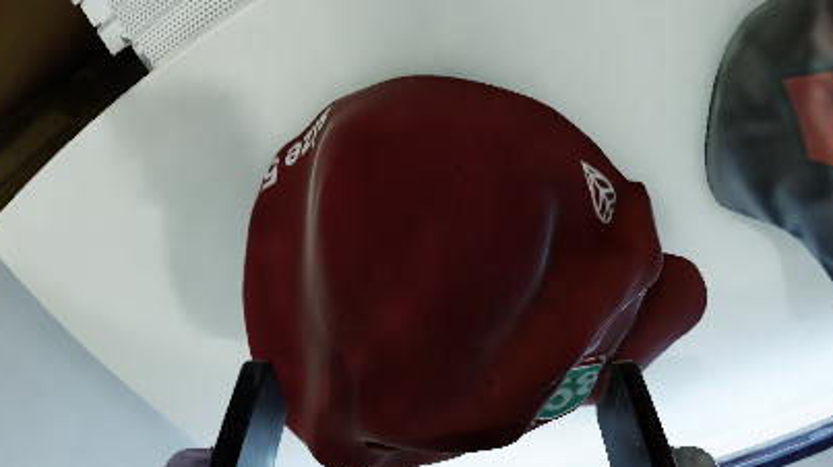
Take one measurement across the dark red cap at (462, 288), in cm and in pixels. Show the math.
True span: about 13.2 cm
Endpoints: (362, 89), (533, 429)
Span in pixels = sqrt((533 - 362)^2 + (429 - 89)^2) = 381 px
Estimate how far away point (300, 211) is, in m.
0.184
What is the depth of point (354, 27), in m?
0.172
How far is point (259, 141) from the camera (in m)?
0.205
